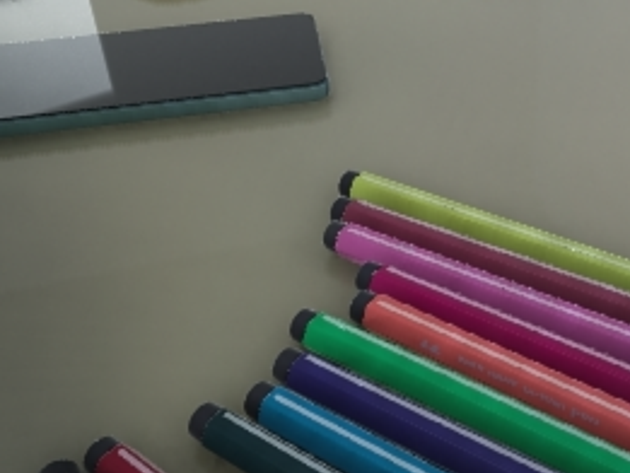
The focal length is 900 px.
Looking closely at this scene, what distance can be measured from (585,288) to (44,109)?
0.22 meters

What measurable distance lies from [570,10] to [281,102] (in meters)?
0.15

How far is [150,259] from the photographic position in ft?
0.93

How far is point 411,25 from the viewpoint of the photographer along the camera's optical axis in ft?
1.34

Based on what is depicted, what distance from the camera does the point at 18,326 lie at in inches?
10.37

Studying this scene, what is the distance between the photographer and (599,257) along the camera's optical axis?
9.59 inches

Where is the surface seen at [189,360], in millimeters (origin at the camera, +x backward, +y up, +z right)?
(-245, -33, -33)

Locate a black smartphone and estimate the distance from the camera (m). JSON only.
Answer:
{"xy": [97, 90], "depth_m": 0.362}

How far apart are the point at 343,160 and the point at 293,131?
0.03 meters

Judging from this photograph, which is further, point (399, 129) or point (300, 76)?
point (300, 76)

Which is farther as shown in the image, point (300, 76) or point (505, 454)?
point (300, 76)

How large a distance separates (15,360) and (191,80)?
14.8 centimetres

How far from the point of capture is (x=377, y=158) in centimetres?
31.8

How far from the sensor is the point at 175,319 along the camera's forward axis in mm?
259

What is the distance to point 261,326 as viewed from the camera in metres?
0.25

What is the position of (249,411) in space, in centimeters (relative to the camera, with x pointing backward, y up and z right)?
(-21.9, -4.1, -1.5)

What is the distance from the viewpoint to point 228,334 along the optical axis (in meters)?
0.25

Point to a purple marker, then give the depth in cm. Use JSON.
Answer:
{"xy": [307, 380], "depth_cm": 22.1}
